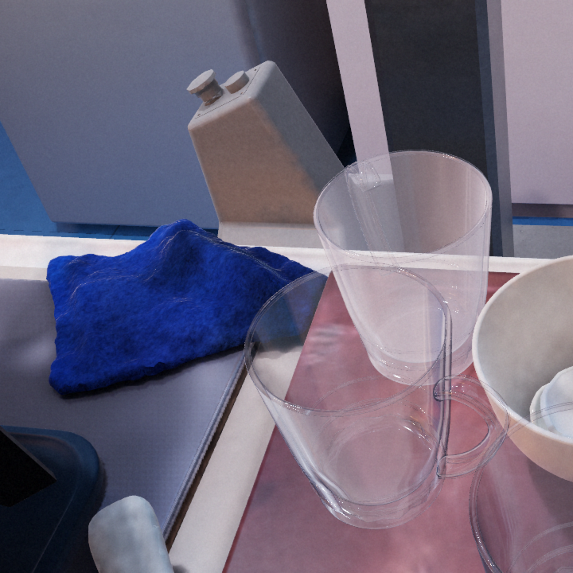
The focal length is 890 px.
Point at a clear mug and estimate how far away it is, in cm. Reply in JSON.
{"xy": [363, 364], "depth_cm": 41.3}
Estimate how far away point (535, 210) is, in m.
1.828
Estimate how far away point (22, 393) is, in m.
0.511
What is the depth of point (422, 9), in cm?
86.8
